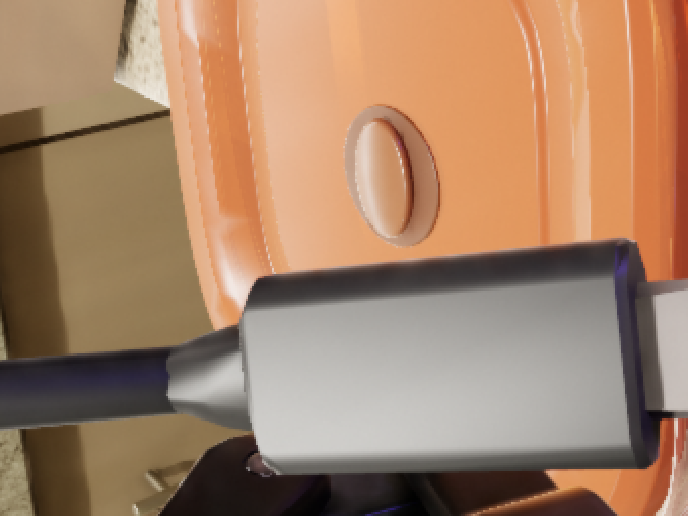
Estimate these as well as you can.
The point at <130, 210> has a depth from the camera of 31.9 in.
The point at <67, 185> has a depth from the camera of 30.5 in.
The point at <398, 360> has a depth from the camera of 2.8 in.
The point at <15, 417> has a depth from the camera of 3.1 in.
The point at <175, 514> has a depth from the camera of 4.3 in.
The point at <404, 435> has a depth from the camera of 2.8 in.
